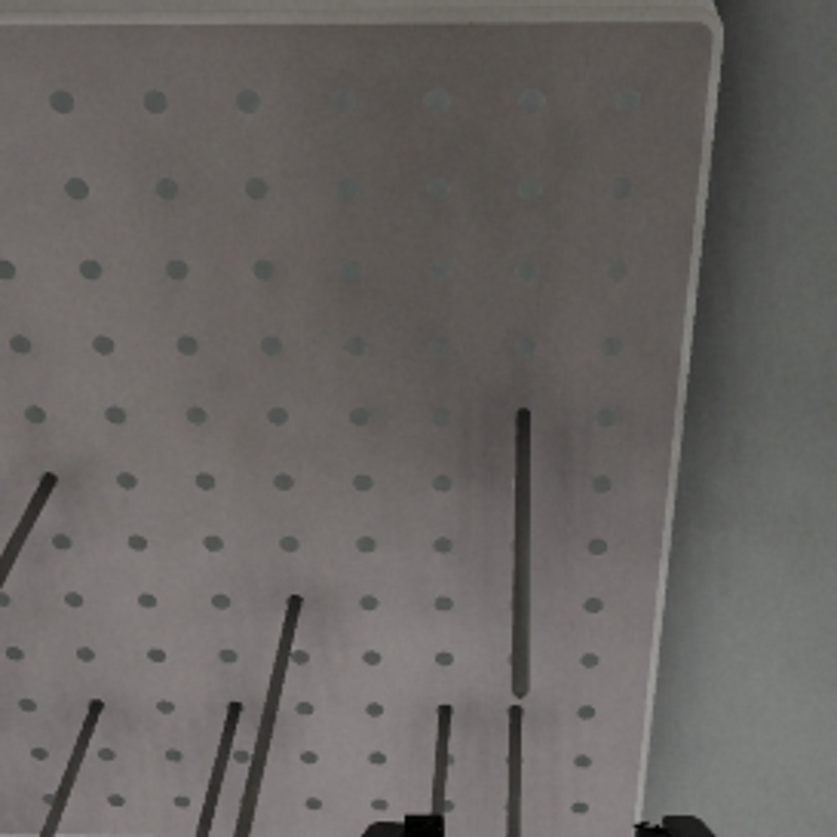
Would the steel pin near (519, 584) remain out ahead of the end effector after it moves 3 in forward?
No

